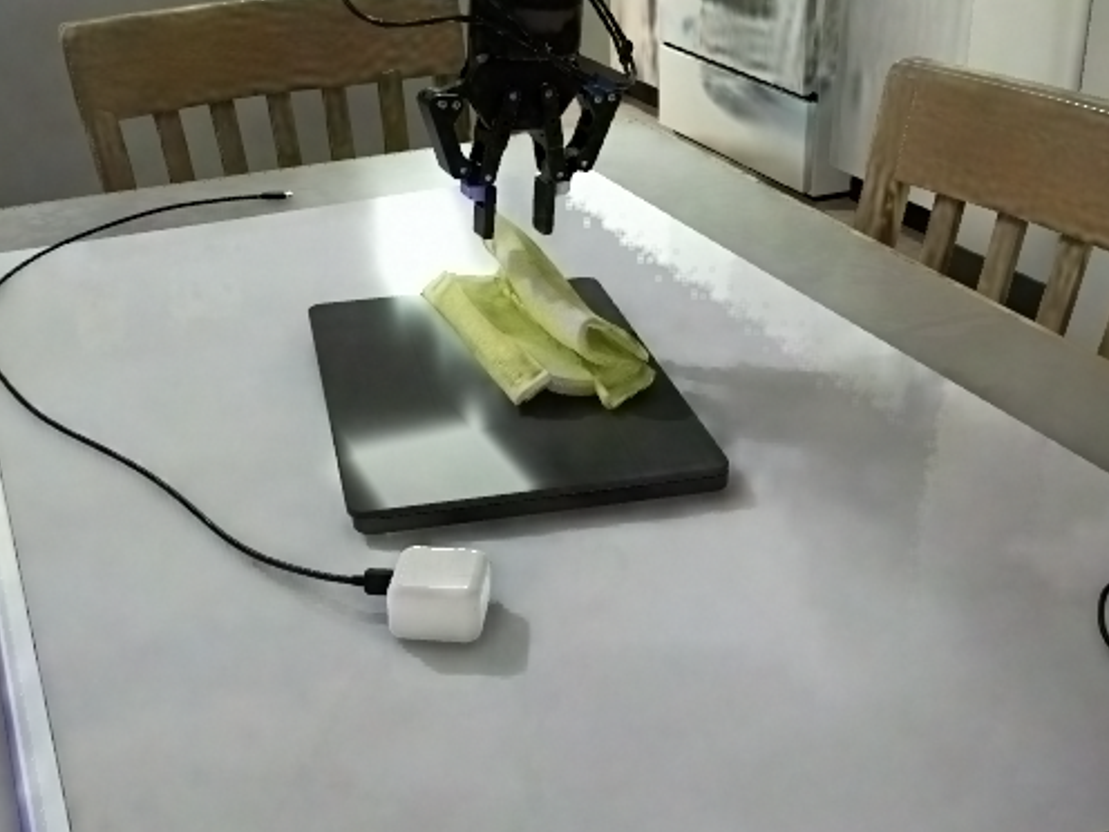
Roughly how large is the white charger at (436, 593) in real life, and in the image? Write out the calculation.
True size ≈ 5.0 cm
Opposite edges: (387, 591), (489, 596)
Apparent size = √((489 - 387)² + (596 - 591)²) = 102 px
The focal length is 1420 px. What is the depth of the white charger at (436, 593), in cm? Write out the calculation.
Depth = focal length × true size / apparent size = 1420 × 5.0 / 102 = 69.6 cm
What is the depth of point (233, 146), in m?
1.519
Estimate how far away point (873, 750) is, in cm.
60.2
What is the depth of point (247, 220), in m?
1.265
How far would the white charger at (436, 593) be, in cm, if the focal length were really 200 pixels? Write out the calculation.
Depth = focal length × true size / apparent size = 200 × 5.0 / 102 = 9.8 cm
